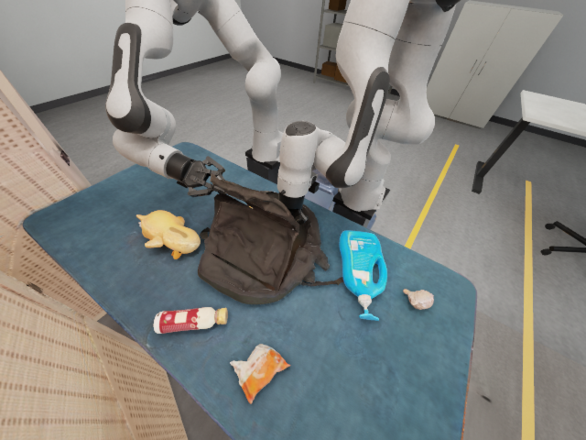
depth of the yellow plush toy @ [168, 233]: 70.1 centimetres
estimated depth of the dark backpack @ [241, 267]: 71.0 centimetres
the blue pump detergent bottle @ [358, 272] depth estimate: 67.9 centimetres
the spot at pixel [275, 85] vs the spot at pixel [200, 275] nearer: The spot at pixel [200, 275]
